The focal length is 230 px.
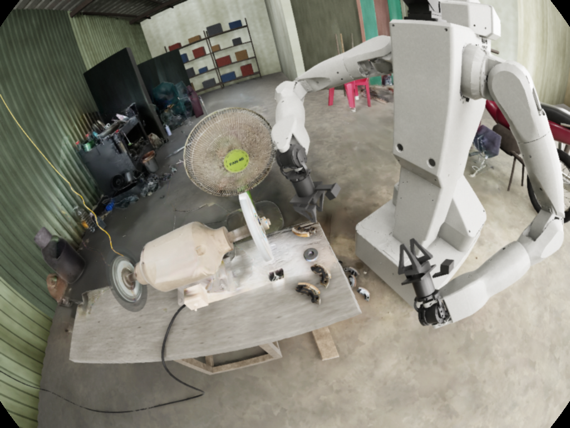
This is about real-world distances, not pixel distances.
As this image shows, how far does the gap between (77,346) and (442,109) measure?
5.047ft

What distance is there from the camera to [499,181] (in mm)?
1367

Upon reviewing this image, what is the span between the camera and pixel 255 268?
2.468 feet

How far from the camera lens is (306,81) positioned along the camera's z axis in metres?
0.819

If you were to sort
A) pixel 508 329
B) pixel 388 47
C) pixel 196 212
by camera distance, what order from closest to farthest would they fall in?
pixel 388 47 < pixel 508 329 < pixel 196 212

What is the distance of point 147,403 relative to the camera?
0.789m

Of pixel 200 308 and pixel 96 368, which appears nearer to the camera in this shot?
pixel 200 308

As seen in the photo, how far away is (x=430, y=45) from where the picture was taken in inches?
14.69

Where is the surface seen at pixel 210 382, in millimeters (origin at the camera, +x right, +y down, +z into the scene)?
(-353, 800, 878)

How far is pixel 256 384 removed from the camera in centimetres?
85.3

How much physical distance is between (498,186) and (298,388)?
6.536 feet

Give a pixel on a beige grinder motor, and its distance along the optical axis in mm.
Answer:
(161, 267), 567 mm

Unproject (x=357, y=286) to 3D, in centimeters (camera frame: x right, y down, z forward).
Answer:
(36.7, 36.7, 112.1)

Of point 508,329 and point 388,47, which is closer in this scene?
point 388,47

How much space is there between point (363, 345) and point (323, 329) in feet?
0.655

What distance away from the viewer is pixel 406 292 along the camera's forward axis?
90.9 cm

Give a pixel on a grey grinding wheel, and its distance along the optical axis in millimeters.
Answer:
(128,294), 603 millimeters

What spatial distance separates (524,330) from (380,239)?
0.986 meters

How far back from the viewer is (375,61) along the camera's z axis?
618 mm
